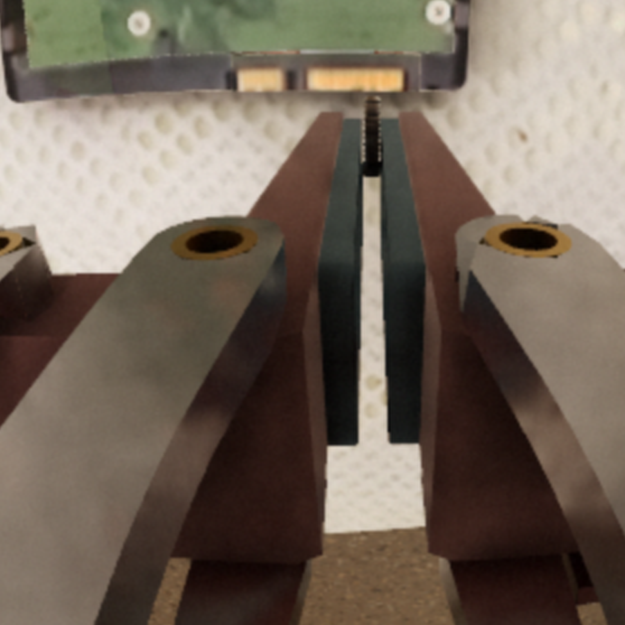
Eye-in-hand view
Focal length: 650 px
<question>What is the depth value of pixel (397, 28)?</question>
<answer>0.11 m</answer>
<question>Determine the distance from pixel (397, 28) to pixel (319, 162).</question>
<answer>0.05 m</answer>
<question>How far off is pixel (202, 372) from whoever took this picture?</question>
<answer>0.03 m</answer>
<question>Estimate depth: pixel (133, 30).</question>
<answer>0.12 m</answer>
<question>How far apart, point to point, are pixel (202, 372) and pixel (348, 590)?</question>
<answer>1.55 m</answer>
